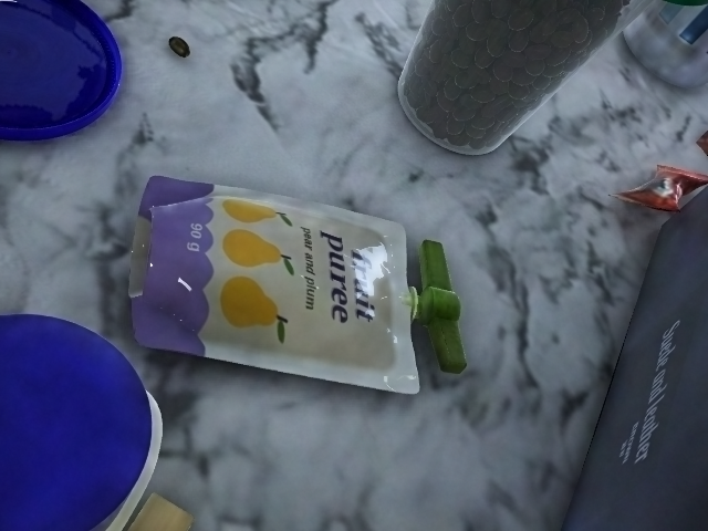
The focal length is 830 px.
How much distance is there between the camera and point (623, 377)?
357mm

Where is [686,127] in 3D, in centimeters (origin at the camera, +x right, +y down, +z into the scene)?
(20.4, -8.5, 50.8)

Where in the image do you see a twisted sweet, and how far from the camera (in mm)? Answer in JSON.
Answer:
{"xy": [660, 198], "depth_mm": 427}

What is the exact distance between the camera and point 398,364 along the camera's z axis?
31.5 centimetres

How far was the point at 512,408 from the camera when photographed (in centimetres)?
33.9

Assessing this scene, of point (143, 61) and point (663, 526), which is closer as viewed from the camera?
point (663, 526)

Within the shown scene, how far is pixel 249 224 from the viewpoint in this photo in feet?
0.996

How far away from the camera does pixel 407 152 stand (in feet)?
1.306

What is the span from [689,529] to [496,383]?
0.419 ft

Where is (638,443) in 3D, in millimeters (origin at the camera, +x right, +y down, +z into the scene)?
(101, 63, 292)

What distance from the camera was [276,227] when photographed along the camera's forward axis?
309 millimetres

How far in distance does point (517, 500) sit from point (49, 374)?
22.6 centimetres

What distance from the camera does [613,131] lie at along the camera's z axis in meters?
0.475

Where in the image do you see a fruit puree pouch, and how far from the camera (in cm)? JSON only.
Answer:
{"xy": [226, 248], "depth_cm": 29.2}

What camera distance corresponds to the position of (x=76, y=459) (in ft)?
0.421

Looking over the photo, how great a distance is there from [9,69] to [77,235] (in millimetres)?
78

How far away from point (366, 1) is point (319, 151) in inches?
4.74

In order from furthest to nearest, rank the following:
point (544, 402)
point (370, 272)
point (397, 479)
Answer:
point (544, 402)
point (370, 272)
point (397, 479)
